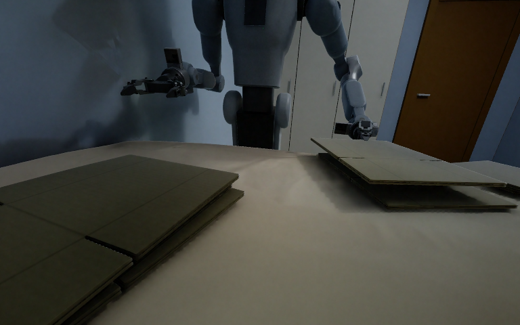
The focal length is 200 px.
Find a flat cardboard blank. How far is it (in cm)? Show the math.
Location: (195, 223)
Opposite edges: (119, 285), (241, 190)
Size in pixels = √((241 - 119)² + (285 - 190)²) = 155 px
Actual size ≈ 16.4 cm
Depth = focal length × actual size / size in pixels = 200 × 16.4 / 155 = 21.2 cm
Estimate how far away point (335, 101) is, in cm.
228.8
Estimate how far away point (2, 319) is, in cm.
9.7
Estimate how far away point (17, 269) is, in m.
0.124
